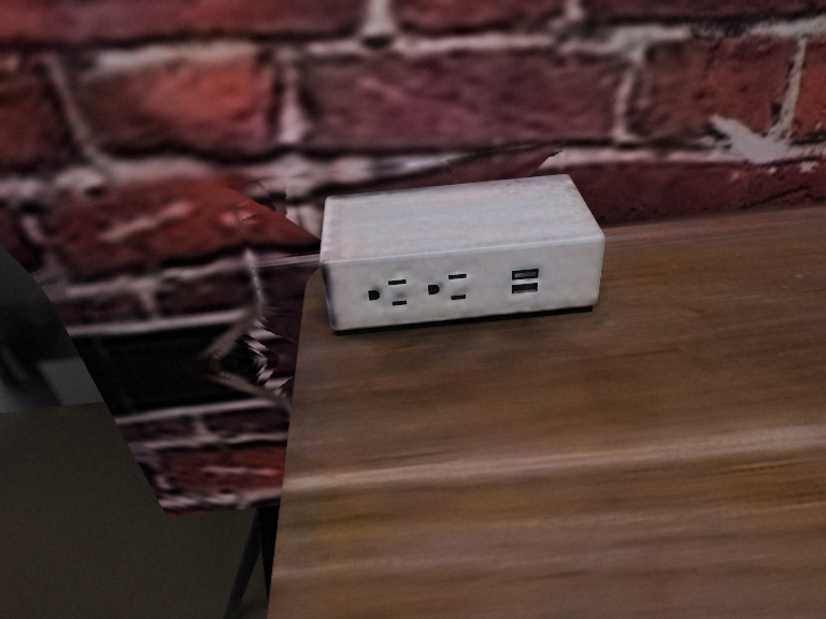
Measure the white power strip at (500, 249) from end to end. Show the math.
True span ≈ 13.8 cm
Endpoints: (319, 267), (605, 240)
Apparent span = √((605 - 319)² + (267 - 240)²) = 287 px
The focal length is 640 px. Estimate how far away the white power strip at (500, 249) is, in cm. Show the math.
Depth = focal length × true span / apparent span = 640 × 13.8 / 287 = 30.8 cm
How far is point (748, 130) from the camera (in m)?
0.375
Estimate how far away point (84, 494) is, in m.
1.335
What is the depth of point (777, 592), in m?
0.219
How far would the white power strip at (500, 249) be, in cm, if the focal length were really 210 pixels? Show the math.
Depth = focal length × true span / apparent span = 210 × 13.8 / 287 = 10.1 cm
